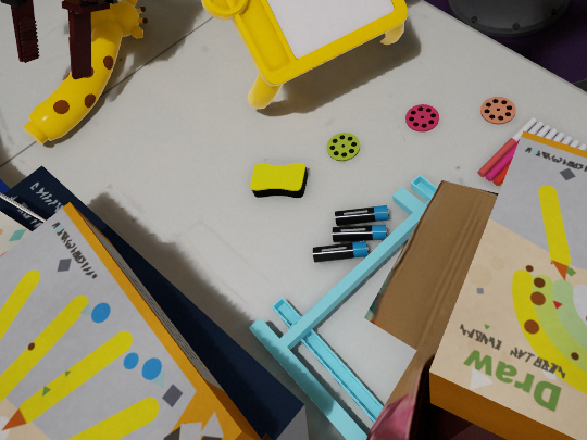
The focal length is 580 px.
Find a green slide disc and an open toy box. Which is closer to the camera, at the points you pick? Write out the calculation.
Green slide disc: at (337, 142), depth: about 58.7 cm
Open toy box: at (585, 292), depth: about 35.0 cm
Depths: 35.0 < 58.7
Answer: open toy box
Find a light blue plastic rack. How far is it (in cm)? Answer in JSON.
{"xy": [285, 354], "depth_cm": 45.6}
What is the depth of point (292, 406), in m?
0.359
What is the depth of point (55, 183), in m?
0.489
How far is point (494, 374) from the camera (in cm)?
33.3
